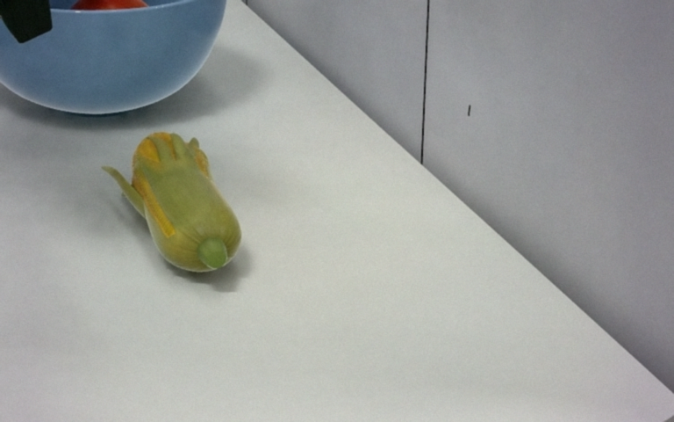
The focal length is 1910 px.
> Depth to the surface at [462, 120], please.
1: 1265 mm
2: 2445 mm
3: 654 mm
1
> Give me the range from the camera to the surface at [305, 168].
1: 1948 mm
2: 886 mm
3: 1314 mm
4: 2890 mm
3
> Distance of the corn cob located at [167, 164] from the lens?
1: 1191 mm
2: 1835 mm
1
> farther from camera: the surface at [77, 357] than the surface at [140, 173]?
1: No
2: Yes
1
